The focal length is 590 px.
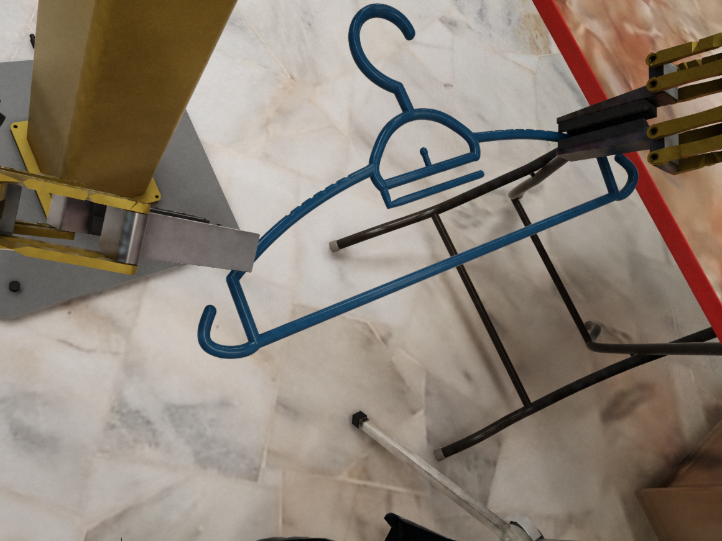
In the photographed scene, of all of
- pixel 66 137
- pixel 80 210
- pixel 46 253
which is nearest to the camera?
pixel 46 253

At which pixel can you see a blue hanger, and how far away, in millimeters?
[311, 205], 381 millimeters

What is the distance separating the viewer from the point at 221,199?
3.814ft

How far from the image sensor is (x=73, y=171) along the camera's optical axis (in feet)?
2.859

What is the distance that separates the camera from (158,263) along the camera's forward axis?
3.471ft

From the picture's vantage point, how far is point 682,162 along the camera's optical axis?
412 mm

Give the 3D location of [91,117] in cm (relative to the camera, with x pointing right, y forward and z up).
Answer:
(-34.5, 75.3, 19.5)

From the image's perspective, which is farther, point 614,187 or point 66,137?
point 66,137

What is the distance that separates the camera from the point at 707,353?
3.137 feet

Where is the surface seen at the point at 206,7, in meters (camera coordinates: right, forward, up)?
(-0.170, 0.647, 0.289)

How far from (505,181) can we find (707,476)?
865 mm

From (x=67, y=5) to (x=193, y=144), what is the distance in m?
0.523

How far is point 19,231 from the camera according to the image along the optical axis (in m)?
0.296

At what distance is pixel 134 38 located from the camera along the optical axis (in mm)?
641

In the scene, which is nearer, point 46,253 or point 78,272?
point 46,253

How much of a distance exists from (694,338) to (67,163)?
1.118 m

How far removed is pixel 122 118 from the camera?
788 mm

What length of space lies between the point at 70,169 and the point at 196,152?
12.93 inches
